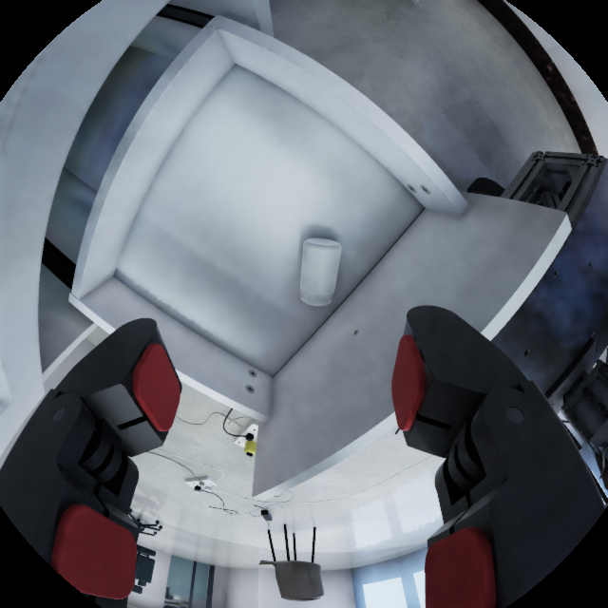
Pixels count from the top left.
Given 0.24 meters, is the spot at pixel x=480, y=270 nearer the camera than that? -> Yes.
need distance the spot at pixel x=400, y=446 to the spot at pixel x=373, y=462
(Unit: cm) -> 17.4 centimeters.
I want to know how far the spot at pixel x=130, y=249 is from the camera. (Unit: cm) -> 27.0 centimeters.
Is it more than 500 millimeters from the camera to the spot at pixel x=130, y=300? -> No.
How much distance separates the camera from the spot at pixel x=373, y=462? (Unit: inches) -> 43.0 inches.
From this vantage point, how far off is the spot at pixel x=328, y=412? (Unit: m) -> 0.213 meters.
